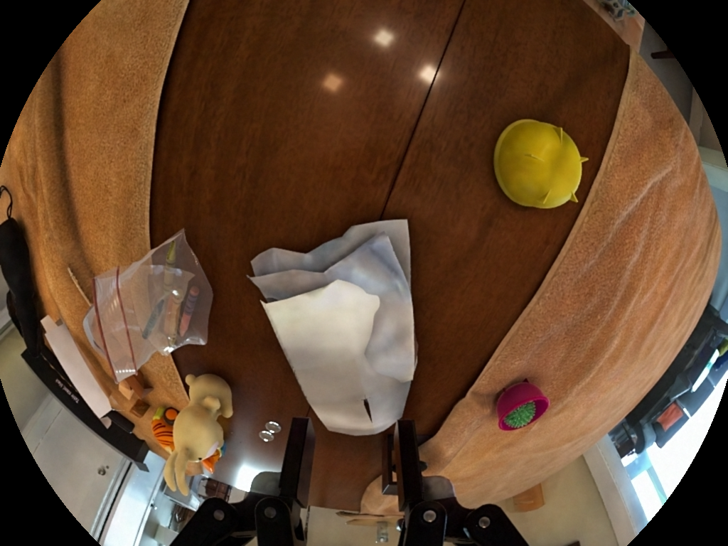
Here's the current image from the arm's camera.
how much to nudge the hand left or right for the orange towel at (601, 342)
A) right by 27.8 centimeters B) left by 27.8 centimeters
A
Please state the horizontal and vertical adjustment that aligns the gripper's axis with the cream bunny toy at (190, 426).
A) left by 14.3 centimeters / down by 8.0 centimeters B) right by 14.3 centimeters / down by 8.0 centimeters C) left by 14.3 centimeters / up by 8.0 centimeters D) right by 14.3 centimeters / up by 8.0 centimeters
A
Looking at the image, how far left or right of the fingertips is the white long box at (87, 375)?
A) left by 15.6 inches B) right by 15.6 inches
A
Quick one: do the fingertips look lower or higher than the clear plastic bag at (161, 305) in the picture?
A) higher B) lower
B
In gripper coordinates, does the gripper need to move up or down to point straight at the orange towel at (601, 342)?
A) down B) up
A
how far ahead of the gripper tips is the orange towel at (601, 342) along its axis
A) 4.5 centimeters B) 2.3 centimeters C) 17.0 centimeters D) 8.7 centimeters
D
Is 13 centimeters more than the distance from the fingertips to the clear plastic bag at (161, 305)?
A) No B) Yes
A
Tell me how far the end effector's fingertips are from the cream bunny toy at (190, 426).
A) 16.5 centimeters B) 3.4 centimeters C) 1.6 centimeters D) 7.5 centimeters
A
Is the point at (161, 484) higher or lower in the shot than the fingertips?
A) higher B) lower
B
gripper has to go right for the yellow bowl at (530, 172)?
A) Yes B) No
A
